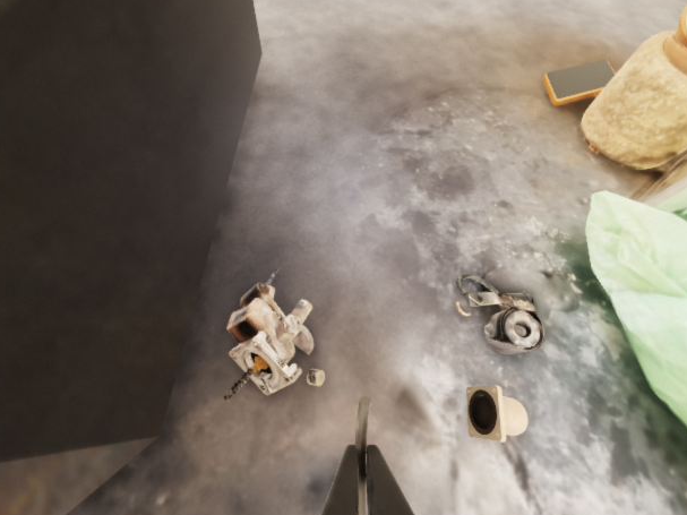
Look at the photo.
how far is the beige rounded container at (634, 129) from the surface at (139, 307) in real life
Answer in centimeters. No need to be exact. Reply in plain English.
Taking depth into account, the surface at (139, 307) and the beige rounded container at (634, 129) are 59 centimeters apart.
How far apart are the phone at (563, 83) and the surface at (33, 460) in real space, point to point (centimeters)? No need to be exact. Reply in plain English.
The distance separating the phone at (563, 83) and the surface at (33, 460) is roughly 75 centimeters.
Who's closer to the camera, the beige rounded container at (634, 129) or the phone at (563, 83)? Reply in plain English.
Between the beige rounded container at (634, 129) and the phone at (563, 83), the lens is nearest to the beige rounded container.
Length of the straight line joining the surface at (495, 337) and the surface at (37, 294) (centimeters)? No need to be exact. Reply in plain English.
Going straight from the surface at (495, 337) to the surface at (37, 294) covers 33 centimeters.
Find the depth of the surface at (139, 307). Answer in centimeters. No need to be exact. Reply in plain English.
From the viewpoint of this photo, the surface at (139, 307) is 19 centimeters away.
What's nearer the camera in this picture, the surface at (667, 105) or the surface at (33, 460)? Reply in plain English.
Checking the surface at (667, 105) against the surface at (33, 460), the one with less depth is the surface at (33, 460).
